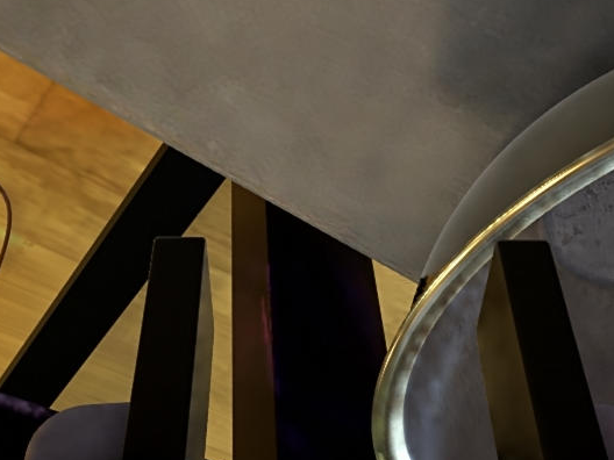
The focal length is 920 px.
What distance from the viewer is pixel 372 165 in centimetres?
26.9

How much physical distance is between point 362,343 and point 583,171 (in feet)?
1.546

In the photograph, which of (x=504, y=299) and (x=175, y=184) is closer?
(x=504, y=299)

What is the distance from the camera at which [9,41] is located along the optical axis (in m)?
0.235

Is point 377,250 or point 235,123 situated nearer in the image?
point 235,123

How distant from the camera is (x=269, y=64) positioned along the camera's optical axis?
24.4cm

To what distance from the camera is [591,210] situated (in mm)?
284

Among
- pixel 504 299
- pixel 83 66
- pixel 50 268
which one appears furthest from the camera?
pixel 50 268

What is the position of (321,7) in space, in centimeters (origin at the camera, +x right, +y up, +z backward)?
(0.4, 5.7, -23.4)

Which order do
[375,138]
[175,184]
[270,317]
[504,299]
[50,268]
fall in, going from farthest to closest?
1. [50,268]
2. [175,184]
3. [270,317]
4. [375,138]
5. [504,299]

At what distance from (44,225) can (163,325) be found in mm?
1209

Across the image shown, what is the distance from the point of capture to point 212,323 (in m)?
0.137

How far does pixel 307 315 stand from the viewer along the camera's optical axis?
62.0 centimetres

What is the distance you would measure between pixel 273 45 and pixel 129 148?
977 mm

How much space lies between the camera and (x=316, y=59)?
9.61 inches

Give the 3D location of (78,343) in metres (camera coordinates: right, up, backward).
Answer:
(-0.315, -0.156, -1.257)

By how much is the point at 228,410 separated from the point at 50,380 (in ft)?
1.204

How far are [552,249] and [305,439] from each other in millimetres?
283

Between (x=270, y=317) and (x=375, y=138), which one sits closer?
(x=375, y=138)

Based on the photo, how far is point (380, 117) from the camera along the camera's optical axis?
0.258 metres

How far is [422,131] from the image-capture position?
0.262 m

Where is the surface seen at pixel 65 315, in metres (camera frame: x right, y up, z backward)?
(-0.322, -0.114, -1.218)

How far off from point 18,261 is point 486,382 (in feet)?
4.142
